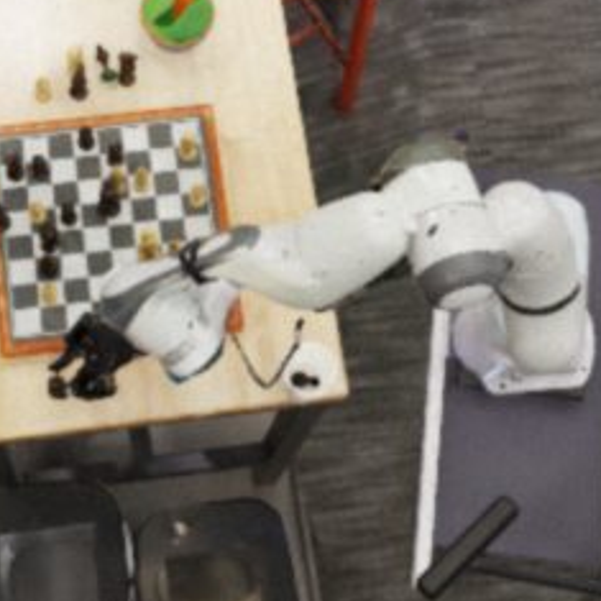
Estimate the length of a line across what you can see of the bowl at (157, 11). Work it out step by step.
Physical size ~ 11.0 cm
Edge pixels: (143, 11), (212, 11)
Apparent size = 212 - 143 = 69 px
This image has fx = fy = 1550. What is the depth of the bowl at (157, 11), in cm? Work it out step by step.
Distance from the camera = focal length * physical size / apparent size = 1550 * 11.0 / 69 = 247.1 cm
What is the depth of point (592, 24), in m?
3.640
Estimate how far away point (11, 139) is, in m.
2.456
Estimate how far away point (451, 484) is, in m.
2.459
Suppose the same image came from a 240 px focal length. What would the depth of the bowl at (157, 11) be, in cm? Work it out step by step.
Distance from the camera = focal length * physical size / apparent size = 240 * 11.0 / 69 = 38.3 cm
